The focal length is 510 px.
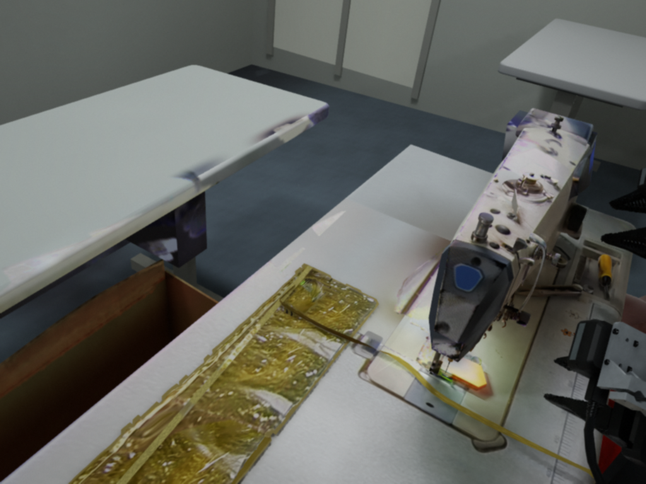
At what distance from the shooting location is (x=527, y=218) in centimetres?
59.4

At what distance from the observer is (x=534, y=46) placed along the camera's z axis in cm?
222.9

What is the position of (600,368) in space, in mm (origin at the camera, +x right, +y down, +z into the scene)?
(201, 92, 367)

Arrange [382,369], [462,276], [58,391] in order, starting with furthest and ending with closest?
[58,391]
[382,369]
[462,276]

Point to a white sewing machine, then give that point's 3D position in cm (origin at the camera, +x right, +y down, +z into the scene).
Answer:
(480, 315), at (17.2, 8.0, 55.2)

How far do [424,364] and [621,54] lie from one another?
7.376 feet

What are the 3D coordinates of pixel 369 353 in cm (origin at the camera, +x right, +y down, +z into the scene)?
(6.3, 15.1, 68.4)

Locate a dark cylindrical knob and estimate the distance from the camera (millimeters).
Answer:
(573, 215), 821 millimeters

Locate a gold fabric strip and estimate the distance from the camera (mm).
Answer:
(224, 419), 581 mm

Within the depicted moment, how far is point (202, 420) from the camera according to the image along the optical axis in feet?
1.890

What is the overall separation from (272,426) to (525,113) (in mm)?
696

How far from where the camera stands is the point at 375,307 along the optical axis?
757mm

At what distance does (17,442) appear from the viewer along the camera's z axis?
0.893 m

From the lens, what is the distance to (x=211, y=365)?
64.0cm

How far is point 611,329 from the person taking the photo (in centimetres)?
37.6

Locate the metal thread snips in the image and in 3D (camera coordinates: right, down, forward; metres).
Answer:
(538, 291), at (0.351, 0.081, 0.826)

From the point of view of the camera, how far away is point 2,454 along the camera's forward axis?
87.2 centimetres

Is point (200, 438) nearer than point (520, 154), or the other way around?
point (200, 438)

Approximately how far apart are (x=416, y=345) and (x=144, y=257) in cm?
143.5

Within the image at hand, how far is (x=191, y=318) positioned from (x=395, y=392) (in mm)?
597

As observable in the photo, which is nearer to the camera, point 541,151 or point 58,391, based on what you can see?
point 541,151
